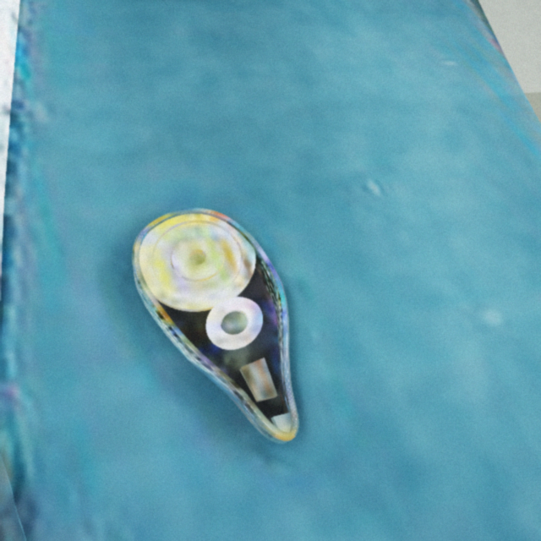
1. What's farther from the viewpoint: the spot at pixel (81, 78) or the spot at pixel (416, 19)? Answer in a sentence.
In terms of distance to the camera, between the spot at pixel (81, 78) and the spot at pixel (416, 19) the larger belongs to the spot at pixel (416, 19).
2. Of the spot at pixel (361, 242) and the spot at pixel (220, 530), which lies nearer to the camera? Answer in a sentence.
Looking at the spot at pixel (361, 242) and the spot at pixel (220, 530), what sits nearer the lens is the spot at pixel (220, 530).
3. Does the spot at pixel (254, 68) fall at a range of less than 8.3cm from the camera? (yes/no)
No.
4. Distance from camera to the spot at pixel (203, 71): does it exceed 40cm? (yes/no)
No.
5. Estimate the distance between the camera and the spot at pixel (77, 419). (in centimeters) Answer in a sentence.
The camera sees the spot at pixel (77, 419) at a depth of 12.5cm.
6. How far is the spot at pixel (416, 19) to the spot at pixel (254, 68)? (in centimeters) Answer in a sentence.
The 3D distance between the spot at pixel (416, 19) and the spot at pixel (254, 68) comes to 10.9cm.
